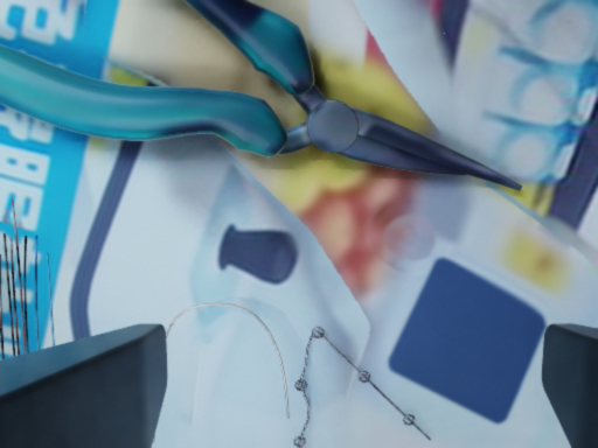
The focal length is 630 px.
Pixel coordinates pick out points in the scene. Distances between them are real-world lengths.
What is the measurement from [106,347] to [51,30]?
13.3 cm

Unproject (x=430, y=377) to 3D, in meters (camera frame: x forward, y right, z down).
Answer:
(0.205, 0.043, 0.050)

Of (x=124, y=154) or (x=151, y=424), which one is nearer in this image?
(x=151, y=424)

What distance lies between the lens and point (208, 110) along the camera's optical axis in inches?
6.70

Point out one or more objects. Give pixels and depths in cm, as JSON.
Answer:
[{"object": "teal handled pliers", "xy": [129, 112], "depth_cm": 16.8}]

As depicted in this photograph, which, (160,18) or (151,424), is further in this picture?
(160,18)

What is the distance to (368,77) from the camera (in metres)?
0.184

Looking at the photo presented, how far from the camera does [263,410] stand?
0.675ft

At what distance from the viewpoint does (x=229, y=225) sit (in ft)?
0.632

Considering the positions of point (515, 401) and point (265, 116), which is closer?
point (265, 116)

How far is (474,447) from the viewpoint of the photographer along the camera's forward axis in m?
0.211

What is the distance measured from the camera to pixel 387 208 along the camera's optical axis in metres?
0.193

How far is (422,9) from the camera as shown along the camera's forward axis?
18.1 cm

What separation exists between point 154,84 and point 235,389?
0.099 metres

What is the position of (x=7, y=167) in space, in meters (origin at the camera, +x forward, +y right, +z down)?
(0.187, -0.087, -0.017)

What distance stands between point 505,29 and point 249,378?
13.3cm

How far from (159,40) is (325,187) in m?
0.065

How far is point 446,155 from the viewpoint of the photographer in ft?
0.598
